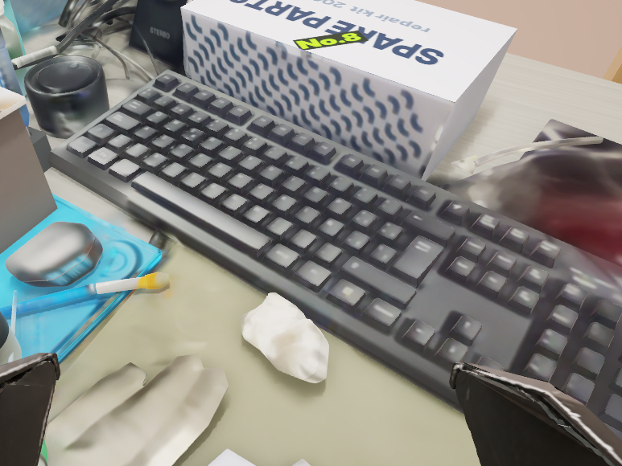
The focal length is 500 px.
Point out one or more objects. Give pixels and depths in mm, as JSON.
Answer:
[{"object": "crumpled white tissue", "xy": [292, 341], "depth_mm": 272}, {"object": "blue brush", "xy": [82, 290], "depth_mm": 299}]

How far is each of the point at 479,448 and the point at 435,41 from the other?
37.1 cm

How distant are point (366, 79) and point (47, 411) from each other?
332mm

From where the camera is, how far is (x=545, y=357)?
29.1cm

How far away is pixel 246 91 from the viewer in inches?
17.35

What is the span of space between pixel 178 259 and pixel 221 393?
11.5cm

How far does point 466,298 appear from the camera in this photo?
317 mm

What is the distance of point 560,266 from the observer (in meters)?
0.337

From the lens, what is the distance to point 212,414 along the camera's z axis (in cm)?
25.1

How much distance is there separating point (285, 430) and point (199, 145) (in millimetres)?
230

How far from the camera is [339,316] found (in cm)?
30.4

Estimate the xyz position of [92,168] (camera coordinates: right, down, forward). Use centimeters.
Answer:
(-17.0, -5.0, 37.6)

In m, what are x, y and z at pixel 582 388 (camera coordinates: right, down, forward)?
(0.141, 0.083, 0.280)

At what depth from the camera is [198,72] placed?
0.461 metres

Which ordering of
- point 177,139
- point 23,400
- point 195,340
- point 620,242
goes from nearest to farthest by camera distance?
point 23,400 → point 195,340 → point 620,242 → point 177,139

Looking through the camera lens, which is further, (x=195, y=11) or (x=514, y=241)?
(x=195, y=11)

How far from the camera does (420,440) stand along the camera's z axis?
26.8cm

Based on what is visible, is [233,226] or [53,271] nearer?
[53,271]
